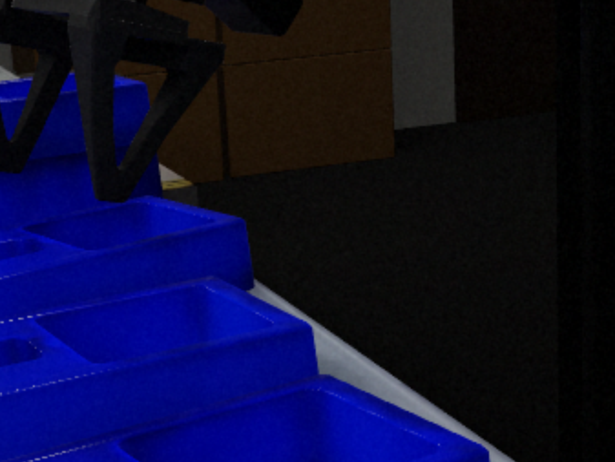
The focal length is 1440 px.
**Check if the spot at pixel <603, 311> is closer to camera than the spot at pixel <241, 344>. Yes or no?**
No.

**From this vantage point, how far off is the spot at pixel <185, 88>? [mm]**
603

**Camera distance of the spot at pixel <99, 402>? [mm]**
443

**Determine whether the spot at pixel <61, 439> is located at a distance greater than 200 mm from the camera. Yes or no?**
Yes.

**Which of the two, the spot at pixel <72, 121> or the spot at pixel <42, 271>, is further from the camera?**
spot at pixel <72, 121>

